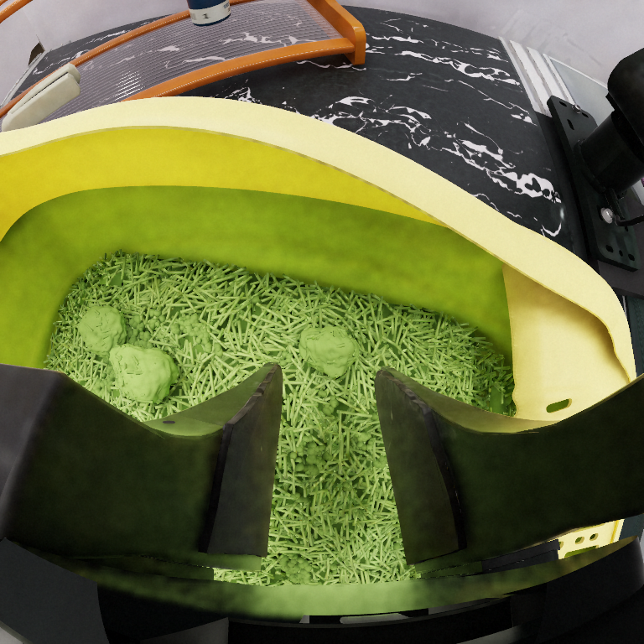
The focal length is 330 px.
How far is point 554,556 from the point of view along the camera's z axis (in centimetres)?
4.4

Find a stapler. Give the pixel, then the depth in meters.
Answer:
[37,106], 0.194 meters

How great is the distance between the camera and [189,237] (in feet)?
0.52

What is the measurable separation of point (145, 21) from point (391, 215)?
1.630ft

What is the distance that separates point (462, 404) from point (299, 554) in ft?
0.46

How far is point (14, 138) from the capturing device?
60 mm

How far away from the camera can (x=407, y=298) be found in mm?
177

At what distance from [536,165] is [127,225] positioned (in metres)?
0.32

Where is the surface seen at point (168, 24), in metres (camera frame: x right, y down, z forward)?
(-0.180, -0.348, 0.246)

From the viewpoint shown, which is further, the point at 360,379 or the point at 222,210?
the point at 360,379

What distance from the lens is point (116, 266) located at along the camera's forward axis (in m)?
0.17

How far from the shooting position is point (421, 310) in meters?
0.18

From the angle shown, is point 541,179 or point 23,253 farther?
point 541,179

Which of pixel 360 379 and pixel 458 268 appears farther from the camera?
pixel 360 379

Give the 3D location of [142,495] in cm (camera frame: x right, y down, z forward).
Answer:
(-1.8, 1.7, 2.6)

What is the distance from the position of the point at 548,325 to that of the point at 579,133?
0.931 feet

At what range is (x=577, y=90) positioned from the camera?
0.28 metres

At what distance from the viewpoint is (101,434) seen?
0.068 ft
